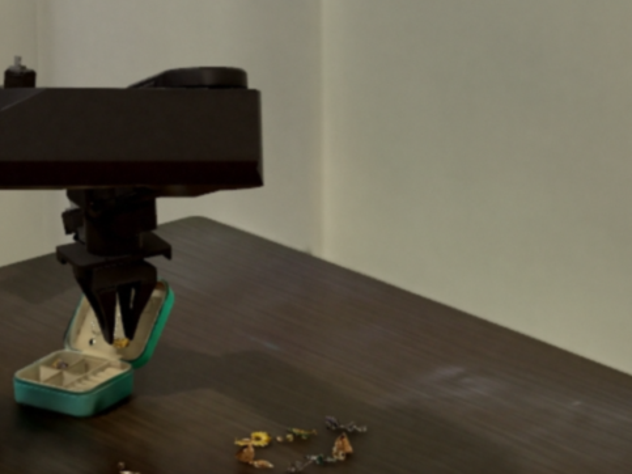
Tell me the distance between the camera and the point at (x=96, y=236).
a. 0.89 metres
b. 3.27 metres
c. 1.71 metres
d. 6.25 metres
b
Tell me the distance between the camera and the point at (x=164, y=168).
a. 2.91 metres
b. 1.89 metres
a
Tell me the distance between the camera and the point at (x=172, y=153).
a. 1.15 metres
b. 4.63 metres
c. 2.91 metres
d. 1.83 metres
c
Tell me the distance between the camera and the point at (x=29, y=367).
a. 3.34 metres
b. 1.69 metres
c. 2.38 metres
a
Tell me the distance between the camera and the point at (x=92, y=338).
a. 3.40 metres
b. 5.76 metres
a
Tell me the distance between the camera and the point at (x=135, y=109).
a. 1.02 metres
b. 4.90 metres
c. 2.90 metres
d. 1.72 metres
c
